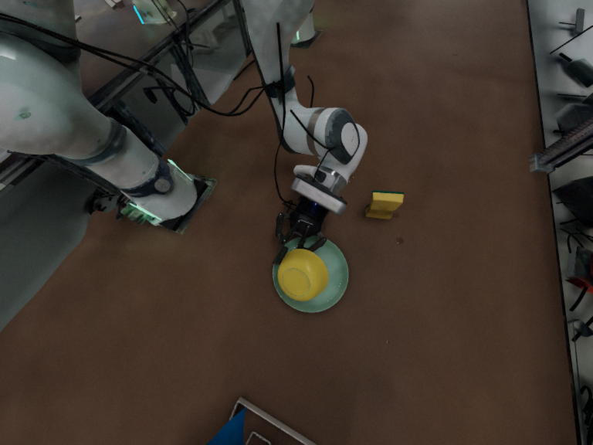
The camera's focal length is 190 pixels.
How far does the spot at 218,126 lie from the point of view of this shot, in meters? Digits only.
0.726
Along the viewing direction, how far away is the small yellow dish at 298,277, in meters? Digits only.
0.392
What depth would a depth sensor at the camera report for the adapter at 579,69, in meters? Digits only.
0.697
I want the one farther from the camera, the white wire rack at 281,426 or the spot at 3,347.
spot at 3,347
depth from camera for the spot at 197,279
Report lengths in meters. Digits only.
0.491
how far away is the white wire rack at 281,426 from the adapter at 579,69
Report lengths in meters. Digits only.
1.479
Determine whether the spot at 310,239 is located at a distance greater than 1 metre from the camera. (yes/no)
No.
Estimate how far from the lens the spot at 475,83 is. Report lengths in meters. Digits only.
0.734
